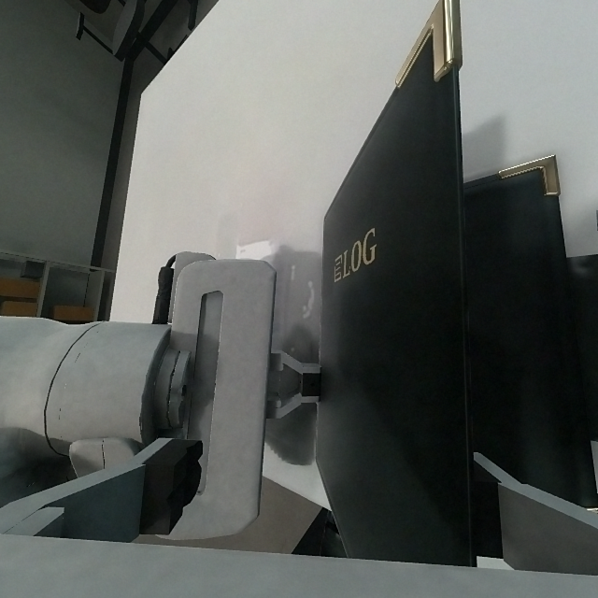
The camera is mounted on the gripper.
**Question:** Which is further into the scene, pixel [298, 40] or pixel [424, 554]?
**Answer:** Pixel [298, 40].

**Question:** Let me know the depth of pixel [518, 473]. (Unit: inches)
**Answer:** 5.2 inches.

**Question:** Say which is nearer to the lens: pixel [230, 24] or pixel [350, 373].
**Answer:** Pixel [350, 373].

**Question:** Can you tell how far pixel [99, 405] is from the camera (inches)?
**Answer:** 4.8 inches.

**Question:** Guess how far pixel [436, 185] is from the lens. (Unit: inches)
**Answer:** 2.8 inches.

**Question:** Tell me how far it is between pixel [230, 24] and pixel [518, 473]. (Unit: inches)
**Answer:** 27.2 inches.

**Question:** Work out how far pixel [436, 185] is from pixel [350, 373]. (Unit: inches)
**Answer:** 3.9 inches.

